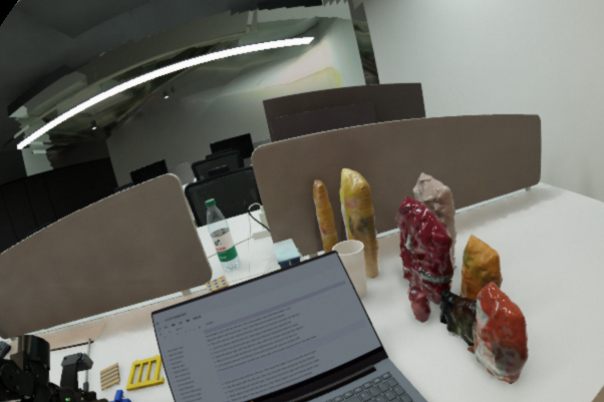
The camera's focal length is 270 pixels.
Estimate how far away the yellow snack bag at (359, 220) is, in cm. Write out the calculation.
Actual size: about 25.5 cm
Edges: (351, 169), (369, 277)
Size in pixels = sqrt((369 - 351)^2 + (277 - 169)^2) = 109 px
Depth = focal length * actual size / size in pixels = 270 * 25.5 / 109 = 63.2 cm
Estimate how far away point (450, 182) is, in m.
0.83
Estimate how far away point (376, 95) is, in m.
0.90
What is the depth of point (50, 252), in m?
0.51
